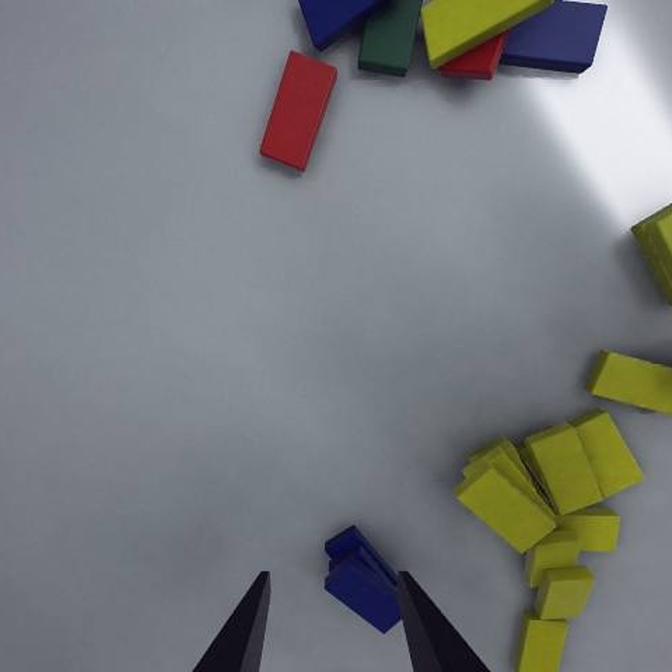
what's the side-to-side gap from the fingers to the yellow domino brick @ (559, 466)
11.0 cm to the right, more or less.
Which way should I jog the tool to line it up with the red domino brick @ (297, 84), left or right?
That's left.
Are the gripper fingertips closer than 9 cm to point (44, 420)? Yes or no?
no
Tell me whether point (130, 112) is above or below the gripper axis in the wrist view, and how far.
Looks like 15.2 cm up.
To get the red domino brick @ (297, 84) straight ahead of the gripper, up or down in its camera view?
Up, as the camera sees it.
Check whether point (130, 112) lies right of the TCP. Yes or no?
no
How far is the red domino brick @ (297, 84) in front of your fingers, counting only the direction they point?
Around 9.4 cm to go.
